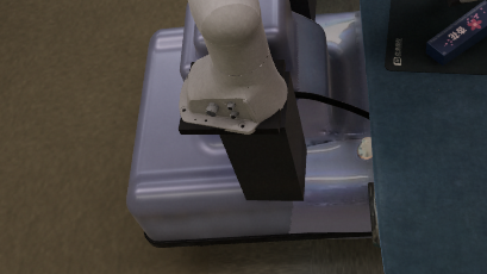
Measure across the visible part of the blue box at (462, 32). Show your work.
Real span ~ 6.1 cm
Endpoints: (454, 21), (472, 46)
Apparent span = sqrt((472 - 454)**2 + (46 - 21)**2) = 31 px
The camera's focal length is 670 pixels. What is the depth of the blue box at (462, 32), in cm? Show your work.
Distance = focal length * real span / apparent span = 670 * 6.1 / 31 = 131.8 cm
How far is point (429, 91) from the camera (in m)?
1.316
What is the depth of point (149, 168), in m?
1.734
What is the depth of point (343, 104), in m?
1.595
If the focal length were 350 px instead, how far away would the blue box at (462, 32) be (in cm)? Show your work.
Distance = focal length * real span / apparent span = 350 * 6.1 / 31 = 68.9 cm
